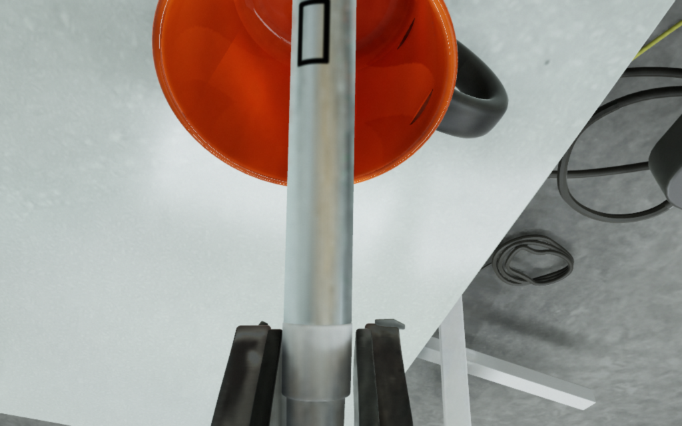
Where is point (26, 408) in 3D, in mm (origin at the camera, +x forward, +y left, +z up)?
(494, 283, -176)

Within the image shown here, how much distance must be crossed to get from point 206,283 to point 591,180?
106.1 centimetres

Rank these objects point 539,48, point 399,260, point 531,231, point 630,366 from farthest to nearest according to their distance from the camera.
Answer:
1. point 630,366
2. point 531,231
3. point 399,260
4. point 539,48

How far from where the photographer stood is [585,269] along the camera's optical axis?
1.39 metres

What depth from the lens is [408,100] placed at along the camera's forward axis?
0.629ft

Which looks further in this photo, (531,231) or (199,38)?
(531,231)

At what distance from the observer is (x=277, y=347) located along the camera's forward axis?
3.21 inches

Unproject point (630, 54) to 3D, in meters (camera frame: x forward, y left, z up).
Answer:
(0.237, -0.125, 0.068)

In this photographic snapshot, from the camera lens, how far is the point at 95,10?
0.781 feet

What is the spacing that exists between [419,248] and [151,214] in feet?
0.52

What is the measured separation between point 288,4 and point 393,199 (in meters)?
0.12

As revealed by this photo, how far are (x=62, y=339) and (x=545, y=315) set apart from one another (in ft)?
4.49

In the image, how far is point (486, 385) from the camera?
1.79m

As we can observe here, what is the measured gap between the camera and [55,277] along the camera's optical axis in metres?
0.36

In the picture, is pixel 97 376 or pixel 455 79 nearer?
pixel 455 79

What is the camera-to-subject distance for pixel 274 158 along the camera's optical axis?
19.5cm

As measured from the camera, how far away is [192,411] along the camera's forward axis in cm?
47.9
